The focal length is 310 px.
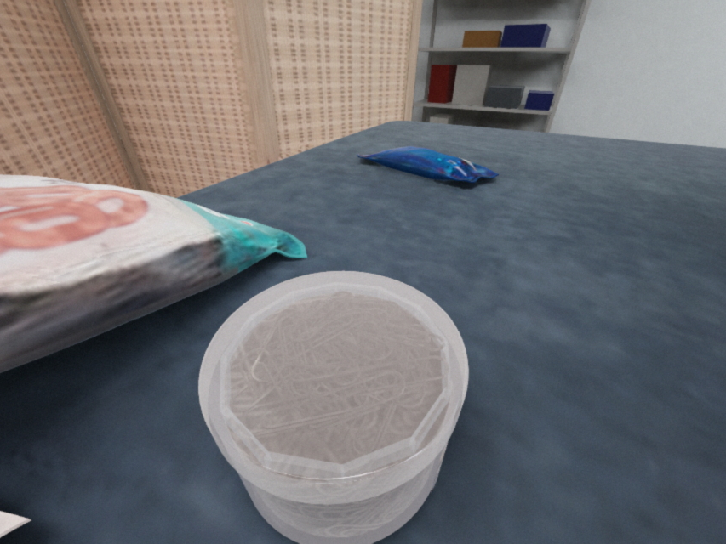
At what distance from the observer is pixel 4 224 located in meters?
0.093

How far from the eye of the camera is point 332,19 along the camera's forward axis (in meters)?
0.745

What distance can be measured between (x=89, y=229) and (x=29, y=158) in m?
0.751

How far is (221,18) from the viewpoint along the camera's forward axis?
0.666 metres

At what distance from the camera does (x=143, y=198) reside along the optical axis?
13.4 centimetres

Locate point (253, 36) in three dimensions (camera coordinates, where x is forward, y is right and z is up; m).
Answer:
(0.666, -0.235, 0.507)

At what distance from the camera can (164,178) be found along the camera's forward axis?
94.7 cm

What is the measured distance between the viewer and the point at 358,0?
2.492 feet

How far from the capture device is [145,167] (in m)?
0.947

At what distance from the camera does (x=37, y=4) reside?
0.664 metres

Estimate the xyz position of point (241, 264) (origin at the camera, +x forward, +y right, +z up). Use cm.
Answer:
(15.3, -6.0, 0.4)

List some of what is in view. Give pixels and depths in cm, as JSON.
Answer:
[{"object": "blue package", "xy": [399, 157], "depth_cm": 32.1}]

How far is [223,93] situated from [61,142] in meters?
0.358

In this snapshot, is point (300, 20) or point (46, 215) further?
point (300, 20)

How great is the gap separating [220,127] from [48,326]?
0.857 meters

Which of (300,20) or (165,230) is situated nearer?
(165,230)

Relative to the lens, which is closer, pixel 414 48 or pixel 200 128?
pixel 200 128
